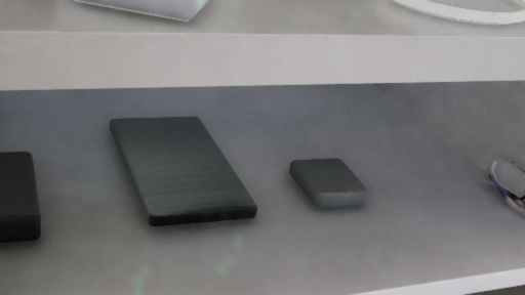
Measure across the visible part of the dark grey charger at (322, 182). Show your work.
True span ~ 6.1 cm
Edges: (297, 184), (360, 180)
Apparent span = sqrt((360 - 297)**2 + (184 - 180)**2) = 63 px
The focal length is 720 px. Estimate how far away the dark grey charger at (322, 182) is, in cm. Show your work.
Depth = focal length * true span / apparent span = 720 * 6.1 / 63 = 69.7 cm
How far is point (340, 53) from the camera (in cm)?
45.2
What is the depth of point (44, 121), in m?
0.754
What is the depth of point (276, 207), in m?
0.664
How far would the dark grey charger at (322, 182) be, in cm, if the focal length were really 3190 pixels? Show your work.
Depth = focal length * true span / apparent span = 3190 * 6.1 / 63 = 308.9 cm
